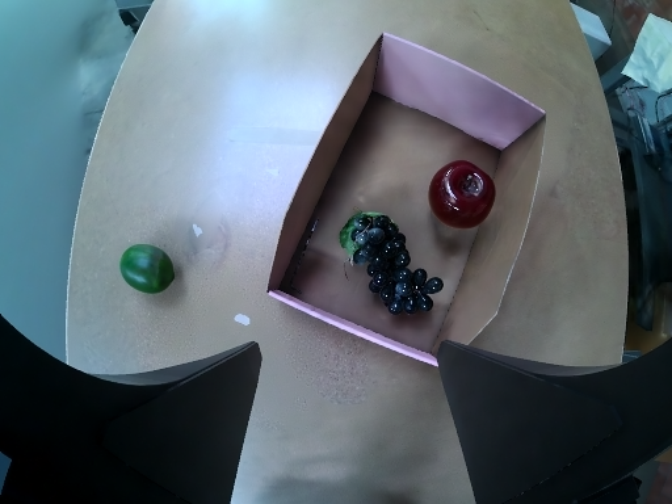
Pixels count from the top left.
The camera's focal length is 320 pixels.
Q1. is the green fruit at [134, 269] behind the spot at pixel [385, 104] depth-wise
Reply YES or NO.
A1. NO

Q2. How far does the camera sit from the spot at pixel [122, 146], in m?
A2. 0.40 m

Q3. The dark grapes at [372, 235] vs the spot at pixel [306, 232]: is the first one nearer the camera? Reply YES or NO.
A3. YES

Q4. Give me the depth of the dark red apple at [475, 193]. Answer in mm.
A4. 311 mm

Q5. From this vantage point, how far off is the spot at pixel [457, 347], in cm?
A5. 11 cm

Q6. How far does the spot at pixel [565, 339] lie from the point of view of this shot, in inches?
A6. 15 in

